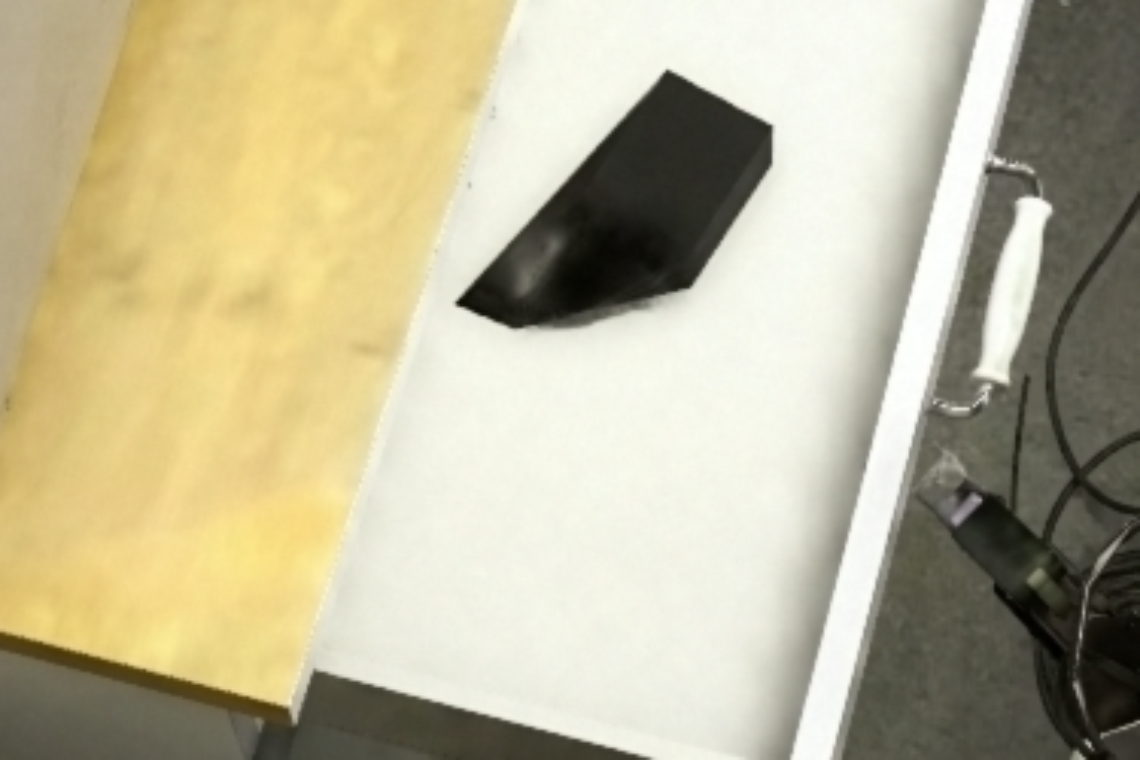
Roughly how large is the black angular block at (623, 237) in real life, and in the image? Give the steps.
Real size ~ 14.0 cm
Opposite edges: (547, 321), (740, 109)
Size in the image = sqrt((740 - 547)**2 + (321 - 109)**2) = 287 px
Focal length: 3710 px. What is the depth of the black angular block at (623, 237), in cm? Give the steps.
Depth = focal length * real size / size in the image = 3710 * 14.0 / 287 = 181.0 cm
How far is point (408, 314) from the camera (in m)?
1.680
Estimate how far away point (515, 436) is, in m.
1.799
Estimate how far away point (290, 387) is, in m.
1.666
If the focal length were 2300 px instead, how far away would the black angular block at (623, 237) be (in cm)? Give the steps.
Depth = focal length * real size / size in the image = 2300 * 14.0 / 287 = 112.2 cm
